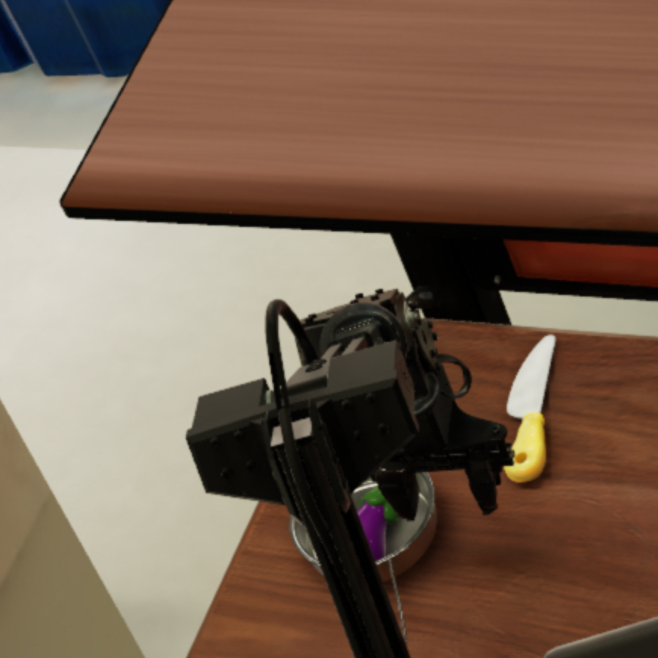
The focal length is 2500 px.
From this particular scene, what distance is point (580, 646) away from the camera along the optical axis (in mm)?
1019

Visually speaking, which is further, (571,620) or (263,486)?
(571,620)

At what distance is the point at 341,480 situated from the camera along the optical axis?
1.162 metres

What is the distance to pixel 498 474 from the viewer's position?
5.089 ft

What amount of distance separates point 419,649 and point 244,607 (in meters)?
0.131

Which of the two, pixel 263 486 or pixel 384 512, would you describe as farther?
pixel 384 512

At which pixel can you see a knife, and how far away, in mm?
(536, 365), 1685 mm

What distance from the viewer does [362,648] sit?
1.190 m

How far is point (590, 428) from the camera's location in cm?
164.0

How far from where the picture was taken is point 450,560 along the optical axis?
1.603 m

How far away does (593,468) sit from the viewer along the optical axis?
1617 millimetres

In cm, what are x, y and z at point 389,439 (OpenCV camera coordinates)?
(2.8, 5.2, 116.8)

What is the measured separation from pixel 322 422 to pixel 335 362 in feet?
0.169

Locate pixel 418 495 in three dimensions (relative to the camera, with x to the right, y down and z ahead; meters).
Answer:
(0.056, 0.104, 1.567)

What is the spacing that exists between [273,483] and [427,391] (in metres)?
0.310

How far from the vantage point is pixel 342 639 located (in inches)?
62.49

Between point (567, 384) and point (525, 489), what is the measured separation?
0.089 metres
